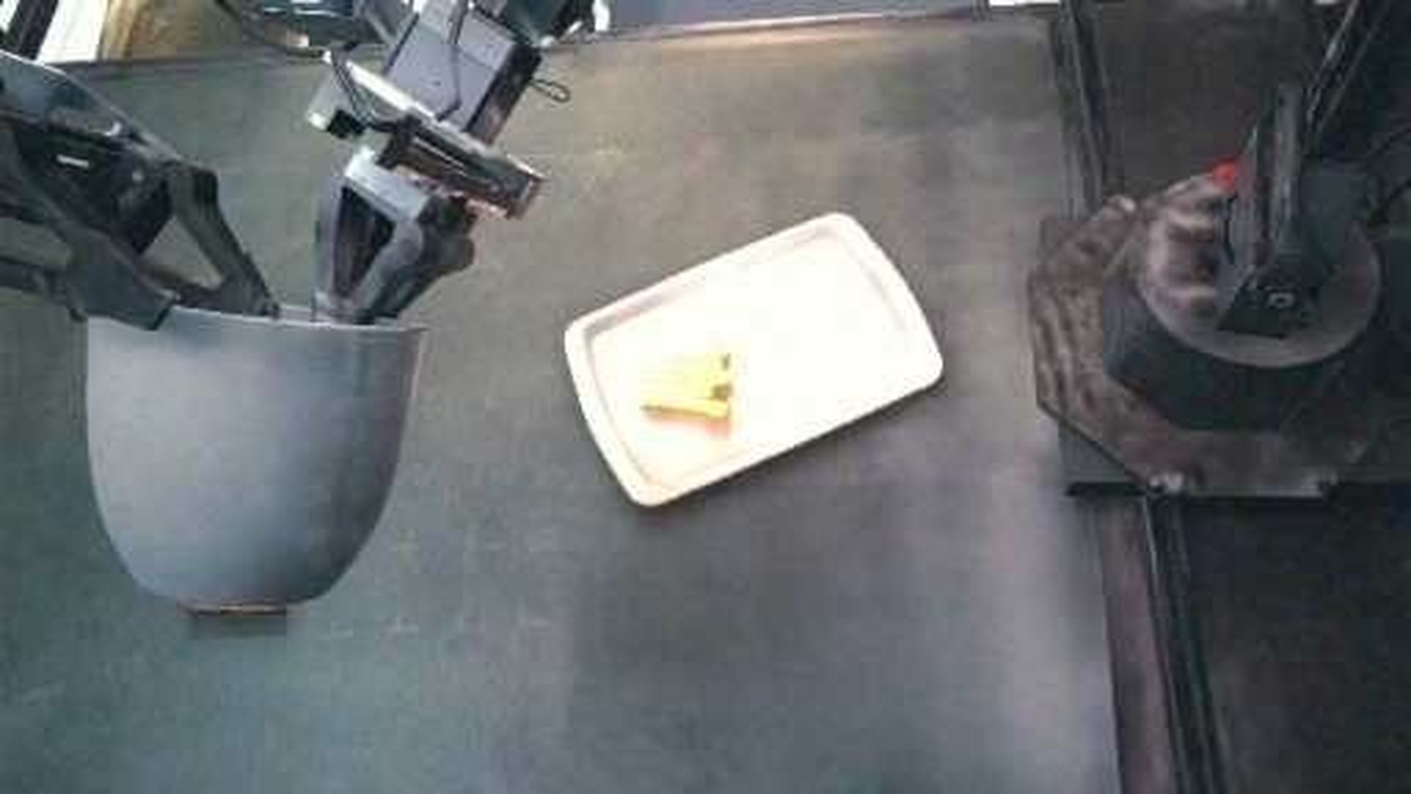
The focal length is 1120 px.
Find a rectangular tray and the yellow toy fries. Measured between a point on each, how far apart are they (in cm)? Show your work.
Rectangular tray: at (833, 332), depth ≈ 72.9 cm
Yellow toy fries: at (673, 387), depth ≈ 71.2 cm
Offset in the image plane ≈ 11.0 cm
Depth offset = 72.9 - 71.2 = 1.7 cm
Distance = sqrt(offset in the image plane^2 + depth offset^2) = sqrt(11.0^2 + 1.7^2) = 11.1 cm
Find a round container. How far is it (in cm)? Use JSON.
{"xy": [191, 503], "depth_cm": 39.1}
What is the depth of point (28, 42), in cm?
93.8
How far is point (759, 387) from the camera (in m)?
0.718
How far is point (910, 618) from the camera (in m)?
0.641
